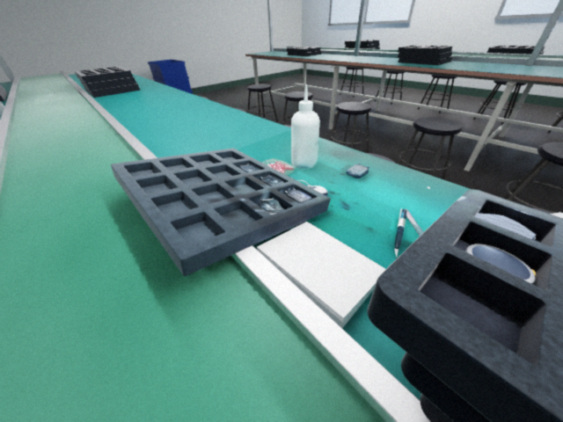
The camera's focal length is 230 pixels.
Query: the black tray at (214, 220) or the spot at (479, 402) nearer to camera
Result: Closer: the spot at (479, 402)
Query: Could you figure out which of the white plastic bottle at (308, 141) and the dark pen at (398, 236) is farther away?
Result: That would be the white plastic bottle.
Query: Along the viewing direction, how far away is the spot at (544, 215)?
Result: Looks like 10.6 inches.
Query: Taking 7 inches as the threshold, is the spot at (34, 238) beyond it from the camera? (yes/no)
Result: Yes.
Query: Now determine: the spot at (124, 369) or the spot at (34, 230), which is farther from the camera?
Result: the spot at (34, 230)
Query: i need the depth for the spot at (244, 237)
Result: Approximately 13.3 inches.
